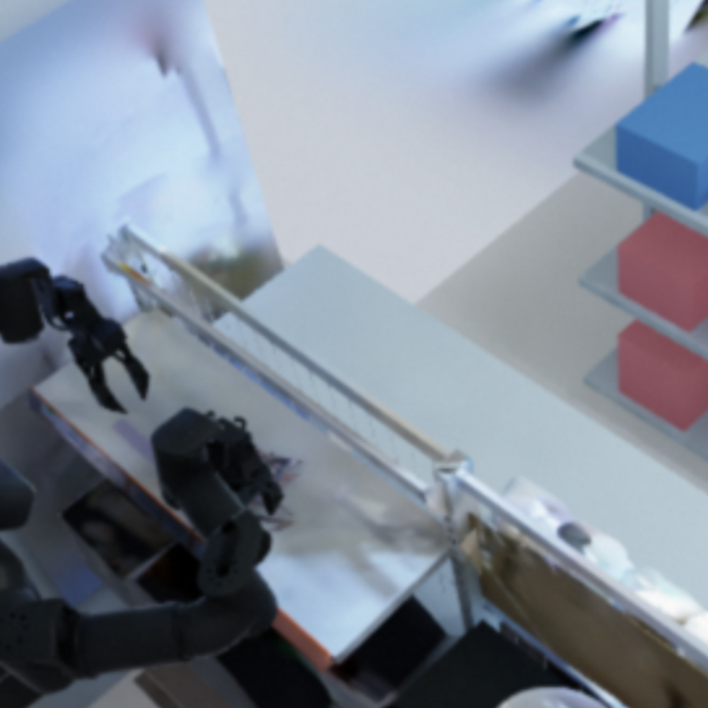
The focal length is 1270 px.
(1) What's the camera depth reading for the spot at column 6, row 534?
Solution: It's 2.83 metres away.
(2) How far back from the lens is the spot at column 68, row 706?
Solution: Roughly 3.27 metres.
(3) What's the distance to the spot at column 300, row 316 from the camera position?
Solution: Looks like 2.56 metres.
